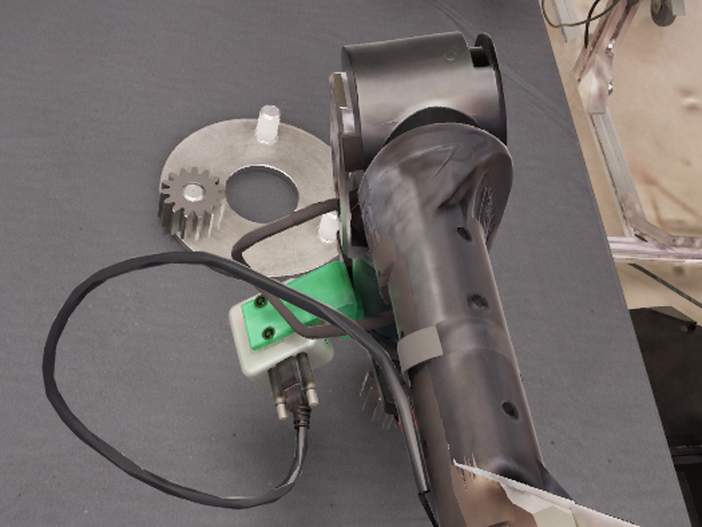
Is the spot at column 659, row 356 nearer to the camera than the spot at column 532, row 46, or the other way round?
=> spot at column 532, row 46
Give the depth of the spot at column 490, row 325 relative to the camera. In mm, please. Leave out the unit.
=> 446
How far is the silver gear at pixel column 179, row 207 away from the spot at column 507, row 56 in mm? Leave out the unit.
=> 331
